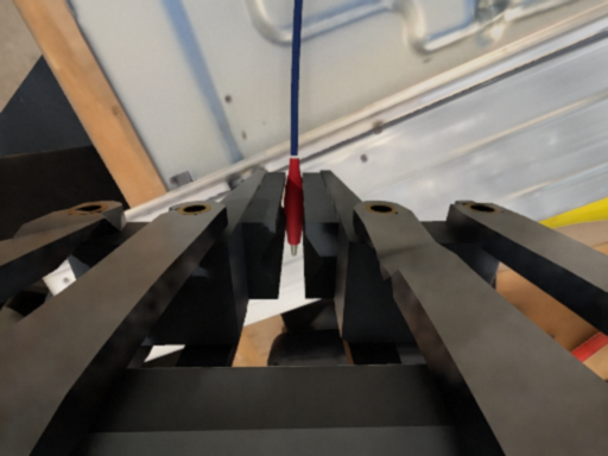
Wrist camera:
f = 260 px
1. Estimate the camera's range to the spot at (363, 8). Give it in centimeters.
The spot at (363, 8) sits about 11.1cm away.
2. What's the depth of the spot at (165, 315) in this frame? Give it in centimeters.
That's 5.1cm.
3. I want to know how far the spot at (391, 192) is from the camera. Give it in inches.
5.0in from the camera.
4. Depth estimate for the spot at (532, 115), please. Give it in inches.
I'd say 4.7in.
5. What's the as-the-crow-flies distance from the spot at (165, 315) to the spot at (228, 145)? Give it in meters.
Around 0.097m.
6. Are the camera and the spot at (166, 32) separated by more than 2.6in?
Yes
